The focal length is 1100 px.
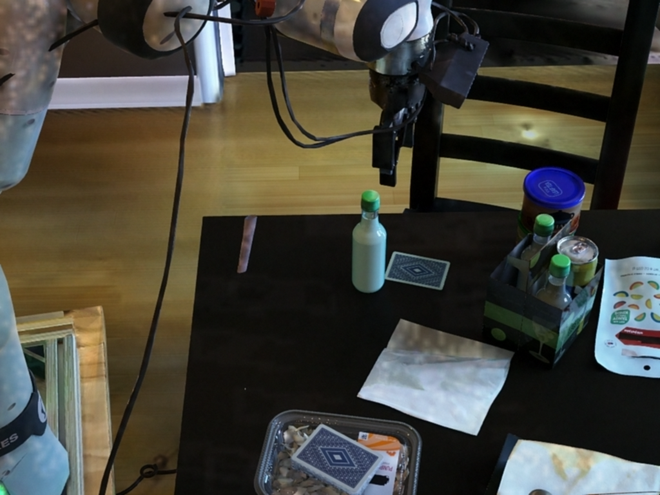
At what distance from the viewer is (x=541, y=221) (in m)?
1.464

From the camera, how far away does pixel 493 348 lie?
151.8 centimetres

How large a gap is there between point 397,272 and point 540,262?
0.854ft

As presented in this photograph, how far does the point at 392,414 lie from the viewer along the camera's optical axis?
4.706 feet

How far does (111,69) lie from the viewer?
325.8 cm

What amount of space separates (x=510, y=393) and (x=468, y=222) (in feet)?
1.150

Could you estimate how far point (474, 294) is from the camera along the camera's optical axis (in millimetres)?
1602

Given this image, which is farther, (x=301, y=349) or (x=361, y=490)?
(x=301, y=349)

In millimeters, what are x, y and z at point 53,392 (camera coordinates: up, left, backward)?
(-177, 340, -1354)

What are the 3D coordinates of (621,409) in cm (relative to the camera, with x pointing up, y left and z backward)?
(-21.1, -37.9, -143.9)

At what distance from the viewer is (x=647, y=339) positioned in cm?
152.4

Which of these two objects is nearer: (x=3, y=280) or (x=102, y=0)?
(x=102, y=0)

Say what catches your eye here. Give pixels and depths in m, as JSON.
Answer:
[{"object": "white paper napkin", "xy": [450, 391], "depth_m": 1.459}, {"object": "blue lidded container", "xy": [548, 183], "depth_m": 1.592}, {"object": "playing card", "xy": [431, 271], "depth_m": 1.636}, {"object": "green capped bottle", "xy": [374, 280], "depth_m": 1.584}]

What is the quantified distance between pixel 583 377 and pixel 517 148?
2.406ft

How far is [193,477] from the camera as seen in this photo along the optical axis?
136.0 centimetres

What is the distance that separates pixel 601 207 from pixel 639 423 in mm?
754

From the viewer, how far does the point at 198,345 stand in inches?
60.11

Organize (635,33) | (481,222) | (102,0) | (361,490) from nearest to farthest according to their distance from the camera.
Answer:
1. (102,0)
2. (361,490)
3. (481,222)
4. (635,33)
